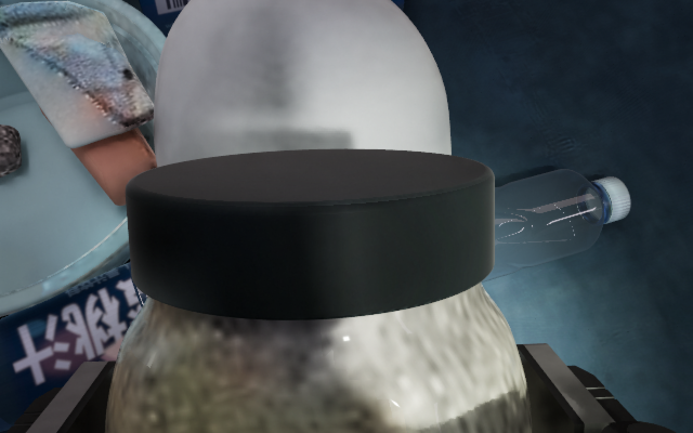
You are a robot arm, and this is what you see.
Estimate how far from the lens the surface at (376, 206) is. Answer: 9.6 cm
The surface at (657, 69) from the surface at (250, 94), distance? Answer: 46.5 cm
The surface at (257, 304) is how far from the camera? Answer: 9.8 cm
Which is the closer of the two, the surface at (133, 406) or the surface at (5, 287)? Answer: the surface at (133, 406)
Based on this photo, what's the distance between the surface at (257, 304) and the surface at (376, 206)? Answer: 2.2 cm
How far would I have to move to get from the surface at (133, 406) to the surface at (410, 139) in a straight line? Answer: 16.7 cm
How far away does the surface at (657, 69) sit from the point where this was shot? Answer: 59.0 cm
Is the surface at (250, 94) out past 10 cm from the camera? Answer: yes
